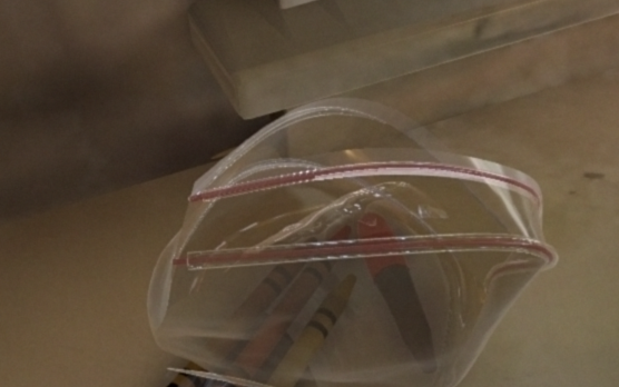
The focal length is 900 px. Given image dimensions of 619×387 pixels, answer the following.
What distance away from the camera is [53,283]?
0.322 meters

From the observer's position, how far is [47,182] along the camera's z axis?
34.2cm

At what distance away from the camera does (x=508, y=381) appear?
283mm

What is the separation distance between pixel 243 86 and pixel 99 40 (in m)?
0.061

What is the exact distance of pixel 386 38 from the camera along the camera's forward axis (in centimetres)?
30.3

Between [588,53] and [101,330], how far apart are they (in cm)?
23.8

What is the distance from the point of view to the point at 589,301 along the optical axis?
307 mm

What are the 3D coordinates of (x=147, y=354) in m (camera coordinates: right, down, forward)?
(-0.053, 0.053, 0.296)

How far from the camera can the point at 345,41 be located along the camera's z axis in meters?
0.300

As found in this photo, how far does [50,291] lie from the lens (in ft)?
1.045

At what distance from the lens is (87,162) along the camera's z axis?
13.55 inches

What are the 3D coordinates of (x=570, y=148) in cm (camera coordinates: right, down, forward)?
(10.6, -1.8, 36.8)

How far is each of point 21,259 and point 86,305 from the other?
0.118 feet

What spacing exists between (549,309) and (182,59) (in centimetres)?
15.8
